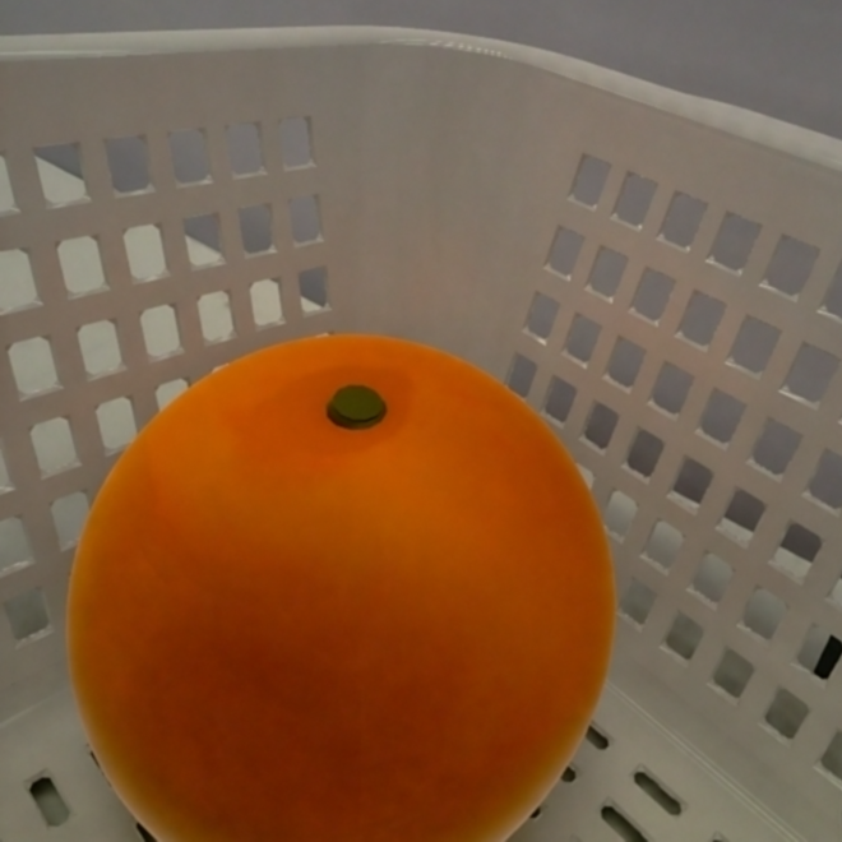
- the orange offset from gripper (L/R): Left by 1.7cm.
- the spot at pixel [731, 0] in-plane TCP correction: Right by 6.6cm; up by 11.6cm.
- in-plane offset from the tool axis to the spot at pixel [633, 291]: Right by 3.5cm; up by 4.5cm.
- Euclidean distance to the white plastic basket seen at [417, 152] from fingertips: 11.9cm.
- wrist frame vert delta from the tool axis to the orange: Up by 1.4cm.
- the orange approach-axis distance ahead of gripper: 1.1cm.
